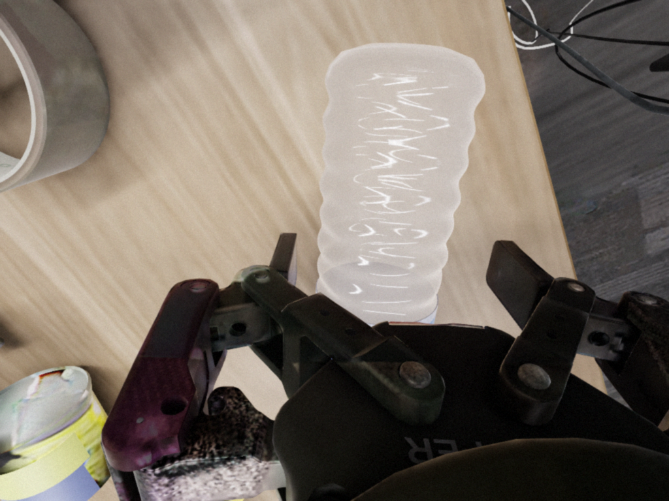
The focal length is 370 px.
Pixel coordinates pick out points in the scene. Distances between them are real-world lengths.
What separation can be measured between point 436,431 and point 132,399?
6.0cm

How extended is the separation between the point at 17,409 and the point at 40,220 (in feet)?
0.38

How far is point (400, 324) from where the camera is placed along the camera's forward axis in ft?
0.34

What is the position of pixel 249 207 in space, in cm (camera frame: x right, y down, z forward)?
(-4.7, -2.4, 20.1)

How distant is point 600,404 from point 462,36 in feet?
0.52

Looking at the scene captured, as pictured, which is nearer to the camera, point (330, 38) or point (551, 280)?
point (551, 280)

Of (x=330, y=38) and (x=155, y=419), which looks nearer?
(x=155, y=419)

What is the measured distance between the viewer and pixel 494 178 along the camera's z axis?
0.19 metres

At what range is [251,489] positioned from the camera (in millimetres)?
73

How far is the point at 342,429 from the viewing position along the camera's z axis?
2.74 inches

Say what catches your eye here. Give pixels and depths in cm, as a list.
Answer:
- clear plastic bottle [392,259]: 14.7 cm
- grey duct tape roll [78,98]: 15.4 cm

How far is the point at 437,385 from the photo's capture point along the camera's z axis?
0.07 meters

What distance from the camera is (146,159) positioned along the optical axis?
190 millimetres

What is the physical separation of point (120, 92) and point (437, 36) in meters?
0.15

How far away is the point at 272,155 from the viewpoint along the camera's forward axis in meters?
0.19

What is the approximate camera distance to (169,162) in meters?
0.19

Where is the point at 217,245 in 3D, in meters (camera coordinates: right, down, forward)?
(-0.067, -0.003, 0.210)

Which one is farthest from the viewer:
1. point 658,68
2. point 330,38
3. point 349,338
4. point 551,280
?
point 658,68
